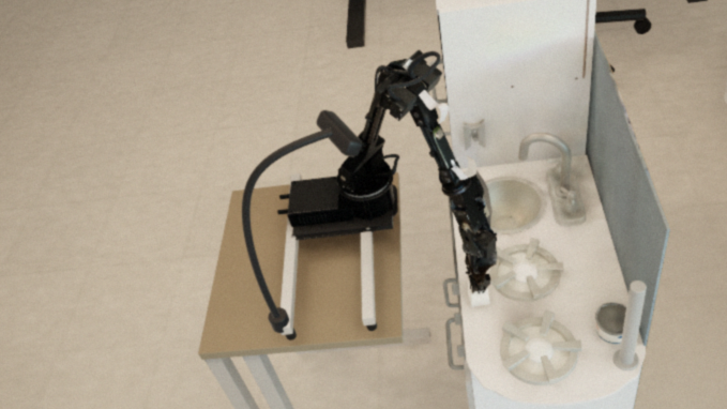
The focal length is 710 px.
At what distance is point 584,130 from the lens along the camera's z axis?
1474 mm

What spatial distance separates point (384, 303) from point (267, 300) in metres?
0.21

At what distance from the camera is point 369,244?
1.27 m

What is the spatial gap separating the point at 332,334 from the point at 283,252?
223 mm

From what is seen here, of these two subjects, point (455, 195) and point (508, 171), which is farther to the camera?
point (508, 171)

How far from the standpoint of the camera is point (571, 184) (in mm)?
1453

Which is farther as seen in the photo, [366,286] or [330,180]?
[330,180]

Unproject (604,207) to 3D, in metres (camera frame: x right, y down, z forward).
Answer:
(0.475, 0.005, 1.394)

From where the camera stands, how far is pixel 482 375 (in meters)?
1.21

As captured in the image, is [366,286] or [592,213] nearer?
[366,286]

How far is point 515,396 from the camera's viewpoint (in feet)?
3.83

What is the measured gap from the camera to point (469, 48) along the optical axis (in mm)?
1338

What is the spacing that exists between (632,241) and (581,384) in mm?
254

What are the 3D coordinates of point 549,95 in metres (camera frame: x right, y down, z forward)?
(0.372, -0.217, 1.413)

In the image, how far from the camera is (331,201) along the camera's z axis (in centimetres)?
130.9

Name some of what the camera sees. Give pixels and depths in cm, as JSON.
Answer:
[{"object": "spout", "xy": [557, 142], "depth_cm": 134.3}]

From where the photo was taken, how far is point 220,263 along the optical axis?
4.485 feet

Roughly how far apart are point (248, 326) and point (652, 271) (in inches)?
26.58
